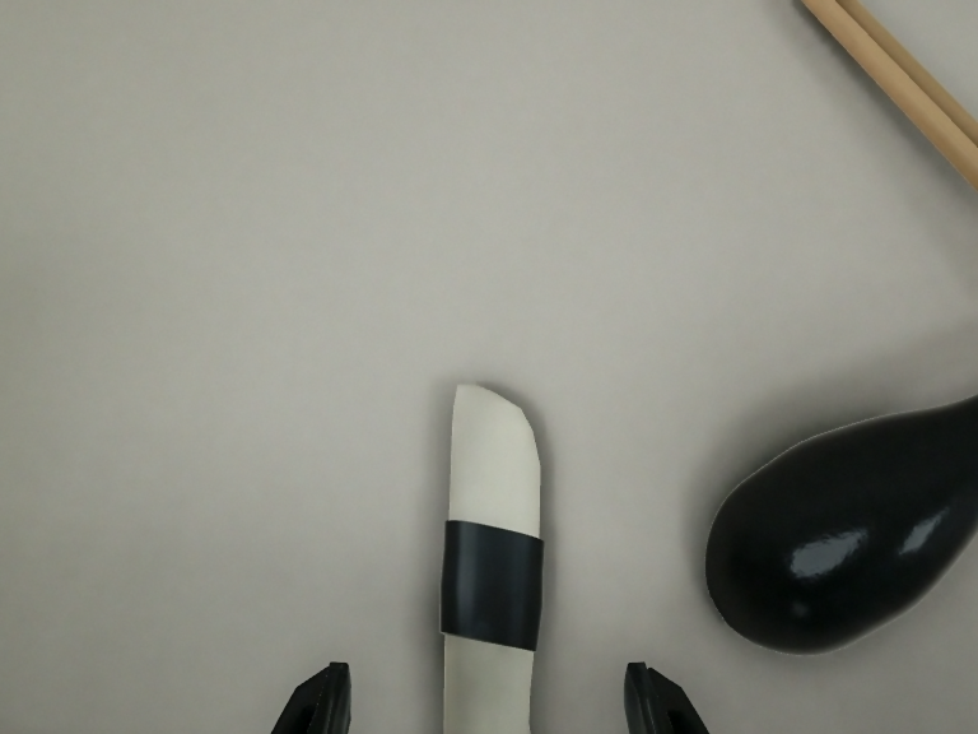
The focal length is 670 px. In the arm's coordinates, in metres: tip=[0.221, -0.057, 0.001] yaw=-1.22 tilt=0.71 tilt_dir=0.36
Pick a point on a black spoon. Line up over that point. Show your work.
Black spoon: pixel (816, 516)
Where the gripper would land: (490, 662)
Offset right in the image ≈ 0.066 m
Offset up in the image ≈ 0.029 m
Image right, in the arm's axes = (cos(yaw), sin(yaw)) = (cos(-1.22), sin(-1.22)) = (0.344, -0.939)
Image up, in the arm's axes = (-sin(yaw), cos(yaw)) = (0.939, 0.344)
Move = offset right × image right + offset up × image up = 0.066 × (0.344, -0.939) + 0.029 × (0.939, 0.344) = (0.050, -0.052) m
New position = tip + move = (0.221, -0.057) + (0.050, -0.052) = (0.271, -0.109) m
Length of the move = √(0.050² + (-0.052)²) = 0.072 m
Lined up before the move (within 0.02 m)? 0.072 ≥ 0.02, so no
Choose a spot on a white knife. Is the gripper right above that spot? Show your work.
White knife: pixel (493, 597)
Where the gripper would land: (490, 662)
Offset right in the image ≈ 0.000 m
Offset up in the image ≈ 0.013 m
Image right, in the arm's axes = (cos(yaw), sin(yaw)) = (cos(-1.22), sin(-1.22)) = (0.344, -0.939)
Image up, in the arm's axes = (-sin(yaw), cos(yaw)) = (0.939, 0.344)
Move = offset right × image right + offset up × image up = 0.000 × (0.344, -0.939) + 0.013 × (0.939, 0.344) = (0.012, 0.004) m
New position = tip + move = (0.221, -0.057) + (0.012, 0.004) = (0.233, -0.053) m
Length of the move = √(0.012² + 0.004²) = 0.013 m
Lined up (within 0.02 m)? 0.013 < 0.02, so yes
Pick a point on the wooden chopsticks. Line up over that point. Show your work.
Wooden chopsticks: pixel (888, 73)
Where the gripper would land: (490, 662)
Offset right in the image ≈ 0.100 m
Offset up in the image ≈ 0.138 m
Image right, in the arm's axes = (cos(yaw), sin(yaw)) = (cos(-1.22), sin(-1.22)) = (0.344, -0.939)
Image up, in the arm's axes = (-sin(yaw), cos(yaw)) = (0.939, 0.344)
Move = offset right × image right + offset up × image up = 0.100 × (0.344, -0.939) + 0.138 × (0.939, 0.344) = (0.164, -0.046) m
New position = tip + move = (0.221, -0.057) + (0.164, -0.046) = (0.385, -0.103) m
Length of the move = √(0.164² + (-0.046)²) = 0.170 m
Lined up before the move (within 0.02 m)? 0.170 ≥ 0.02, so no
